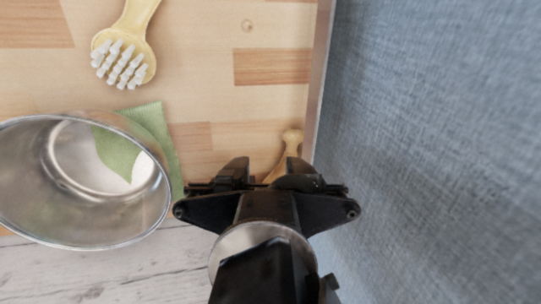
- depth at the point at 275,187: 13.1 cm
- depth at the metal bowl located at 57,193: 20.2 cm
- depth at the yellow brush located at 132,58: 16.3 cm
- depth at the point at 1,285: 19.2 cm
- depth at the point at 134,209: 22.1 cm
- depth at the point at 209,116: 21.0 cm
